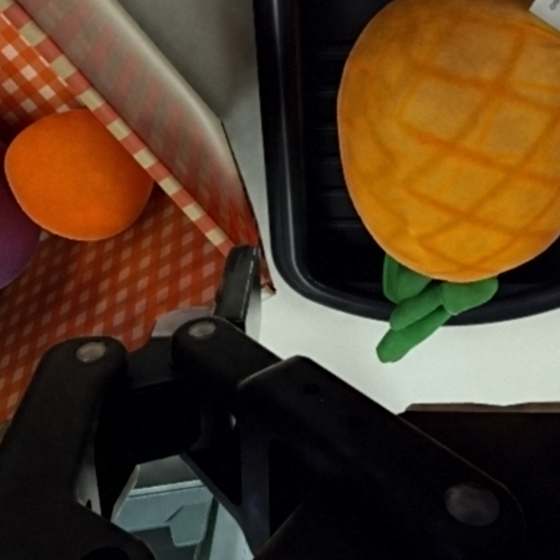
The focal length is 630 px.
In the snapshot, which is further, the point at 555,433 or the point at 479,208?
the point at 479,208

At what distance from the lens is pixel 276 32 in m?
0.214

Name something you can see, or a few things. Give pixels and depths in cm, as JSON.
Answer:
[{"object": "large fruit plush toy", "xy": [494, 61], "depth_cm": 16.0}]

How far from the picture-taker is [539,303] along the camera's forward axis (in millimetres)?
284

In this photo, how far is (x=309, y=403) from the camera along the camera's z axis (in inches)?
3.61

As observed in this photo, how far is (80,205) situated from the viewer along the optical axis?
0.772ft

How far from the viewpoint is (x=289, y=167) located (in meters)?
0.250

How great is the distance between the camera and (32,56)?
0.250 meters

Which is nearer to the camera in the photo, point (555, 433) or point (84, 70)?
point (555, 433)

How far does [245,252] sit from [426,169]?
0.061m

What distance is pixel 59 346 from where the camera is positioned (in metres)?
0.114

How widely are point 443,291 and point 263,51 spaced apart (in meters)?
0.113

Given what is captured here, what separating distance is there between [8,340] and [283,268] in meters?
0.120

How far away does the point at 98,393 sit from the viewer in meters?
0.104

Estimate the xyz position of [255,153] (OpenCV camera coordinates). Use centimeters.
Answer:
(-1.1, -5.9, 28.2)

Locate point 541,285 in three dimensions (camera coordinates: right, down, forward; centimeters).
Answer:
(11.9, 0.1, 28.5)
